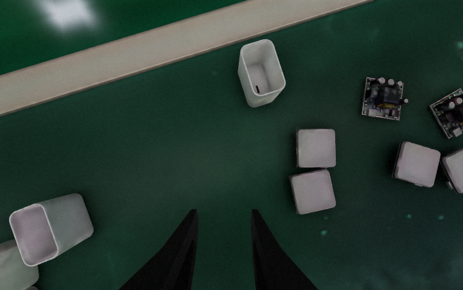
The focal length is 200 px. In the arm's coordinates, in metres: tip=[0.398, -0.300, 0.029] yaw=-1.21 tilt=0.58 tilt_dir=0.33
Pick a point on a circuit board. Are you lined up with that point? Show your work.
Circuit board: pixel (375, 104)
Spot straight below the gripper: (225, 188)
Gap right in the image ≈ 0.152 m
Gap up in the image ≈ 0.086 m
Image right, in the arm's axes = (cos(yaw), sin(yaw)) = (cos(-1.21), sin(-1.21)) = (0.353, -0.936)
Image up, in the arm's axes = (-sin(yaw), cos(yaw)) = (0.936, 0.353)
Move = gap right · image right + gap up · image up = 0.152 · (0.353, -0.936) + 0.086 · (0.936, 0.353) = (0.134, -0.112) m
Goal = tip + move = (0.398, -0.300) + (0.134, -0.112) = (0.532, -0.412) m
Length of the move = √(0.134² + (-0.112)²) = 0.175 m
Lined up (within 0.02 m)? 0.175 ≥ 0.02, so no
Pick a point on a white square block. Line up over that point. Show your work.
White square block: pixel (313, 190)
Spot straight below the gripper: (225, 188)
Gap right in the image ≈ 0.080 m
Gap up in the image ≈ 0.003 m
Image right, in the arm's axes = (cos(yaw), sin(yaw)) = (cos(-1.21), sin(-1.21)) = (0.353, -0.936)
Image up, in the arm's axes = (-sin(yaw), cos(yaw)) = (0.936, 0.353)
Move = gap right · image right + gap up · image up = 0.080 · (0.353, -0.936) + 0.003 · (0.936, 0.353) = (0.031, -0.074) m
Goal = tip + move = (0.398, -0.300) + (0.031, -0.074) = (0.429, -0.374) m
Length of the move = √(0.031² + (-0.074)²) = 0.080 m
Already lined up (within 0.02 m)? 0.080 ≥ 0.02, so no
